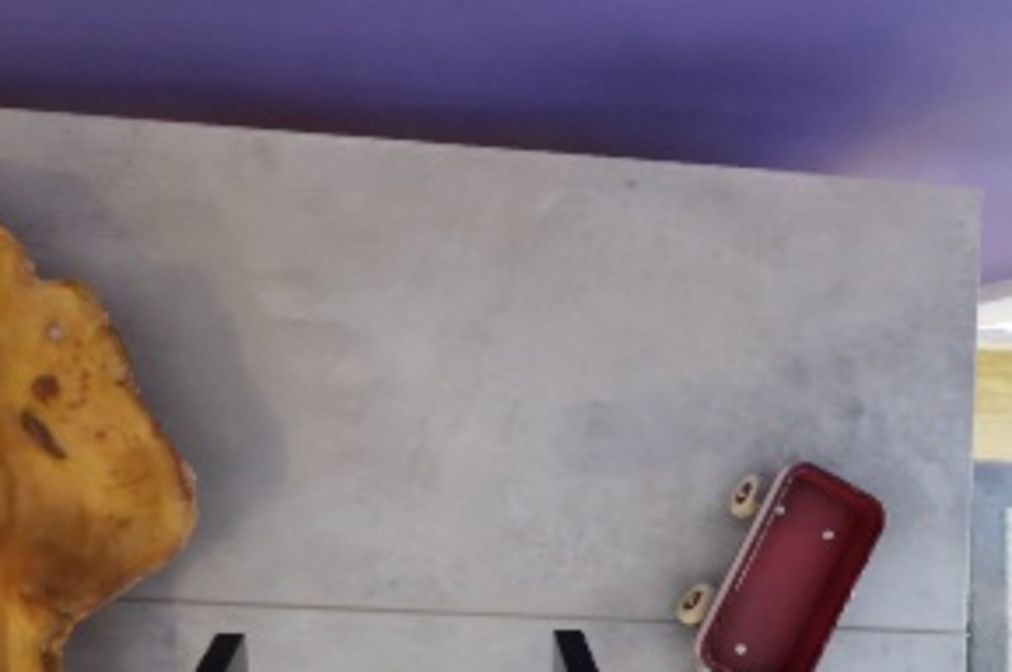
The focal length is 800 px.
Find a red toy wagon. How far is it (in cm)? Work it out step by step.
Pixel: (740, 624)
Edge pixels: (719, 584), (829, 638)
Size in pixels = √((829 - 719)² + (638 - 584)²) = 123 px
Physical size ≈ 5.1 cm
Distance = focal length × physical size / size in pixels = 800 × 5.1 / 123 = 33.2 cm
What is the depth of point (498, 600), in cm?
37.8
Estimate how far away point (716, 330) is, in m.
0.388
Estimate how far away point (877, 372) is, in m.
0.394
